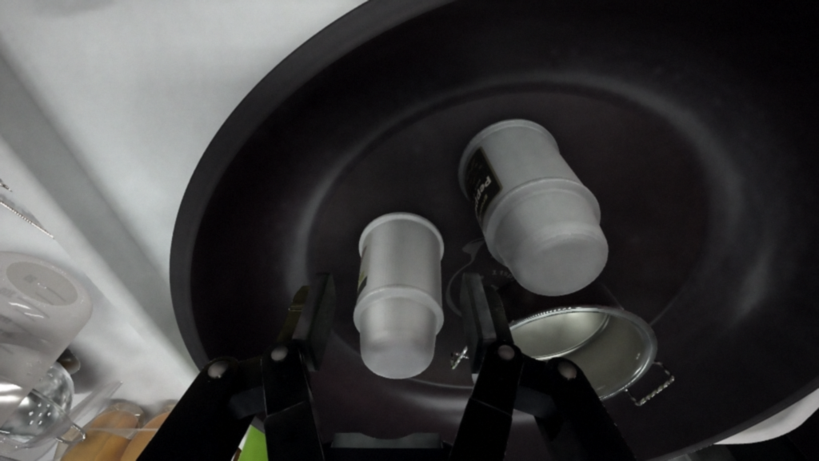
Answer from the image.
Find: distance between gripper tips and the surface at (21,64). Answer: approximately 7.1 in
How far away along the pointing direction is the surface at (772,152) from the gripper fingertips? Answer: approximately 0.7 in
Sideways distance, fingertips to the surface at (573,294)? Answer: right: 3.6 in
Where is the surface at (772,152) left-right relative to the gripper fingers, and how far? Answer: right: 6.3 in
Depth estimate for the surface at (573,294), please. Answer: approximately 6.8 in
